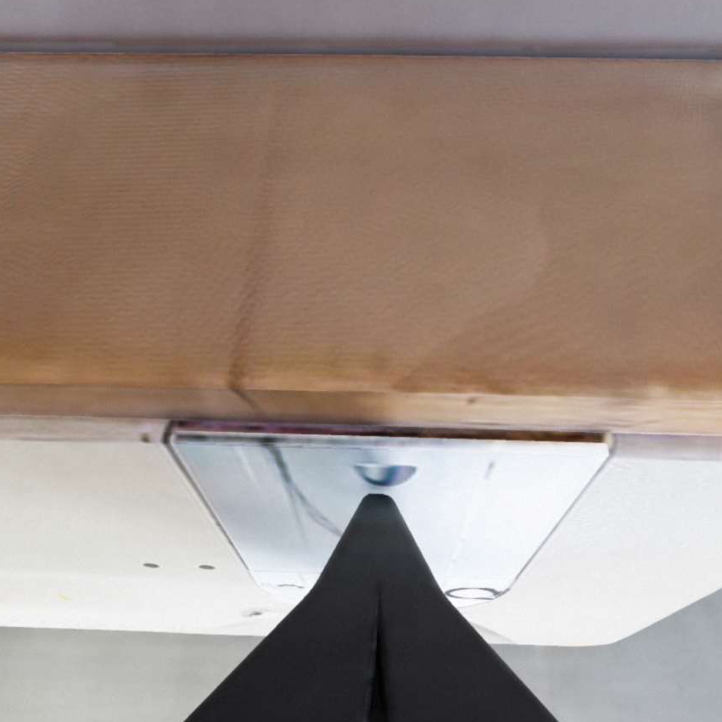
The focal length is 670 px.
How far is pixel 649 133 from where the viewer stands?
113 millimetres

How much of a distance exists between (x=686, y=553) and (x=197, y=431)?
0.104 metres

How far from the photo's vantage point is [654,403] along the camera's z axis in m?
0.088

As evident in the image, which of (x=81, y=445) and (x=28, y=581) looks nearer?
(x=81, y=445)

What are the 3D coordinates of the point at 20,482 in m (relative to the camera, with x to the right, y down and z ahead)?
(-0.058, 0.021, 0.116)

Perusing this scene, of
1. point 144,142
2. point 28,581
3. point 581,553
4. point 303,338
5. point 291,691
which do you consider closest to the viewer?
point 291,691

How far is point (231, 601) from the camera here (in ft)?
0.652

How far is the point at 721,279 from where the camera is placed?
97mm

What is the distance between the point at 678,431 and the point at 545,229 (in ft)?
0.115

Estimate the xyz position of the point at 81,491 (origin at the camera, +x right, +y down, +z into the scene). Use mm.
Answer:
(-49, 23, 119)

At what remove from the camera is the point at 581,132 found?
0.113 meters

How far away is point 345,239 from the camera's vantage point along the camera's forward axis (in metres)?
0.102

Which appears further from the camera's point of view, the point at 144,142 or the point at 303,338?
the point at 144,142

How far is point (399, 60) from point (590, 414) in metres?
0.075

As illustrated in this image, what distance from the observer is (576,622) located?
0.207 m

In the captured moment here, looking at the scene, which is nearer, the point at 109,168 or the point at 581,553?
the point at 109,168

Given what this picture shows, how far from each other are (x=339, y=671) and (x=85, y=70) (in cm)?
11.4

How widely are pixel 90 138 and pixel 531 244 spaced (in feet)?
0.250

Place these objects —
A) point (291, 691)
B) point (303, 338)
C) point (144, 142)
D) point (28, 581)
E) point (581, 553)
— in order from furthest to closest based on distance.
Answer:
point (28, 581)
point (581, 553)
point (144, 142)
point (303, 338)
point (291, 691)

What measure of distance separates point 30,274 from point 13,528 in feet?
0.221

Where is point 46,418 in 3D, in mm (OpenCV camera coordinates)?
(-47, 9, 100)

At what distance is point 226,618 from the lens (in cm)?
22.3

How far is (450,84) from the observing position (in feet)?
0.394
